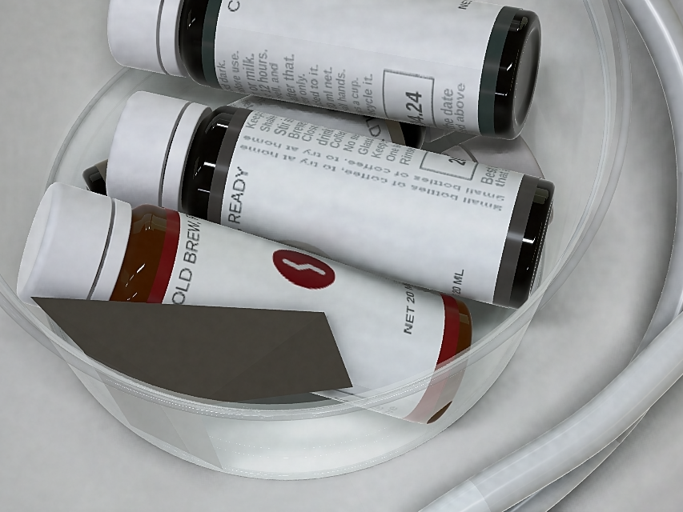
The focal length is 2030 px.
the small bottle located at <342, 190> ↔ the grey power cord located at <540, 466> distance: 5.9 cm
the surface at <515, 106> distance to camera: 36.6 cm
real distance the surface at <327, 502> to the surface at <515, 106>: 8.3 cm
farther of the surface at <616, 117> and the surface at <69, 306>: the surface at <616, 117>
dist the surface at <629, 191> to the surface at <69, 306>: 12.4 cm
point-to-point distance the surface at <675, 301>–the surface at <403, 85>: 6.5 cm
range to the surface at <675, 301>: 37.4 cm
measured depth of the grey power cord located at <540, 466>: 34.4 cm
